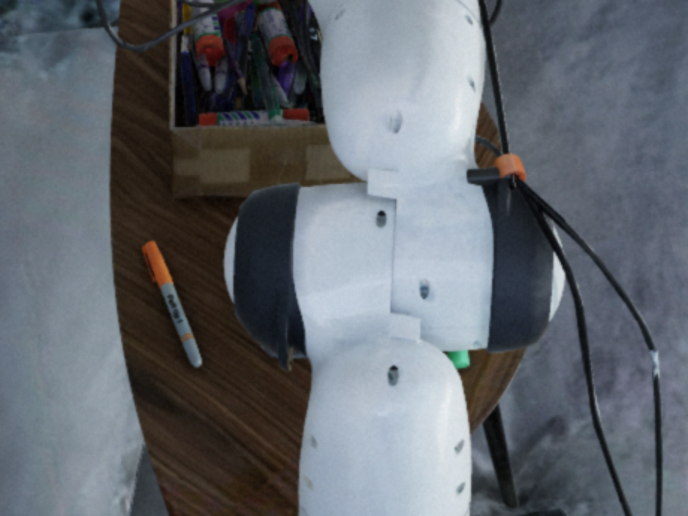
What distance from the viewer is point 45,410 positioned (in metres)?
1.964

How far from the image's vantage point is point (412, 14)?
119.6 centimetres

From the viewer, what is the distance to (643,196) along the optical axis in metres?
2.382

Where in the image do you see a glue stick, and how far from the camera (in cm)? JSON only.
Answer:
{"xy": [201, 33], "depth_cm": 176.9}

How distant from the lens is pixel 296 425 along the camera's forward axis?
1.621m

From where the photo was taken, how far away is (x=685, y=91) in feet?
8.225

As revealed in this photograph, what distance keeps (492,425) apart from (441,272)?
87.7cm

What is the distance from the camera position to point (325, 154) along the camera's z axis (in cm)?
170.3

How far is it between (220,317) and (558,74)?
942 millimetres

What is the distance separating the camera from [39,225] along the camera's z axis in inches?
83.02

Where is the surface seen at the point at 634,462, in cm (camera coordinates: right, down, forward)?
(33.5, 23.6, 215.9)

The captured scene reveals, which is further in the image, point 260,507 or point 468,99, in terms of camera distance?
point 260,507

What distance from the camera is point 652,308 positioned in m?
2.278

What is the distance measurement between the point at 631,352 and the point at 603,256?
0.466ft

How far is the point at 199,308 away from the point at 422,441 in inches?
22.90

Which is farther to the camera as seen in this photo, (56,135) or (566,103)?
(566,103)

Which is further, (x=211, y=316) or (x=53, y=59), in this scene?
(x=53, y=59)

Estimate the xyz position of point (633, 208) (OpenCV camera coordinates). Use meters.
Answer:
(0.366, -0.062, 2.369)
